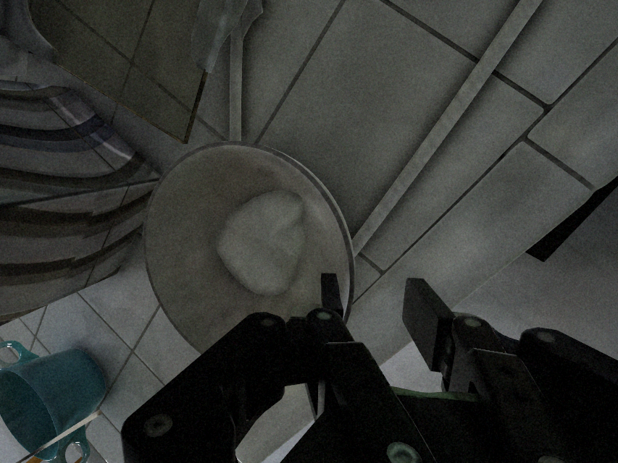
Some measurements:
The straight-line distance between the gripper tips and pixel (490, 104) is 10.7 centimetres.
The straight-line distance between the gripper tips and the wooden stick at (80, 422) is 25.5 centimetres.
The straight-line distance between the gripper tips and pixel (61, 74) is 29.1 centimetres.
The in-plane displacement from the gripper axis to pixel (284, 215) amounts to 4.2 centimetres to the left and 2.3 centimetres up.
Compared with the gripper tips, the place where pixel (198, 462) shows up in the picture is lower.
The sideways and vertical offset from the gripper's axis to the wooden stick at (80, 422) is 19.9 centimetres to the left and 14.7 centimetres down.
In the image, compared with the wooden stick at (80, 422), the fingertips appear higher.
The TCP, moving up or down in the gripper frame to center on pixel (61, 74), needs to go 11.5 centimetres up.
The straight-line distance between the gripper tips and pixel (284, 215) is 7.6 centimetres.
